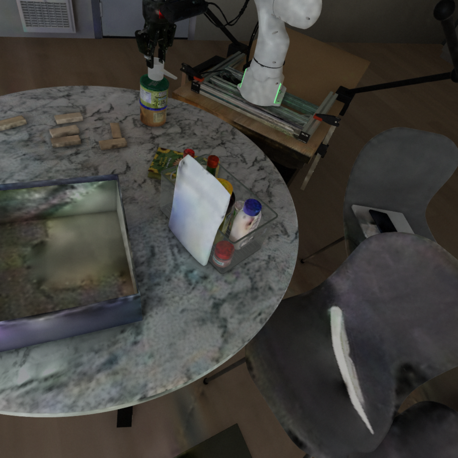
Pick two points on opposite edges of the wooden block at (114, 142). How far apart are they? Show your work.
Actual span ≈ 7.7 cm
Edges: (99, 145), (126, 141)
Apparent span = sqrt((126 - 99)^2 + (145 - 141)^2) = 27 px
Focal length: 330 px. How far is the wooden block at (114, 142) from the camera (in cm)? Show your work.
Distance = focal length * actual span / apparent span = 330 * 7.7 / 27 = 94.1 cm
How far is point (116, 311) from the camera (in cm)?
59.7
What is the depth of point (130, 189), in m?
0.885
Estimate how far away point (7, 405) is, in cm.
53.5
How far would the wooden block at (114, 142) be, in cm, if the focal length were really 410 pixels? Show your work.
Distance = focal length * actual span / apparent span = 410 * 7.7 / 27 = 116.9 cm
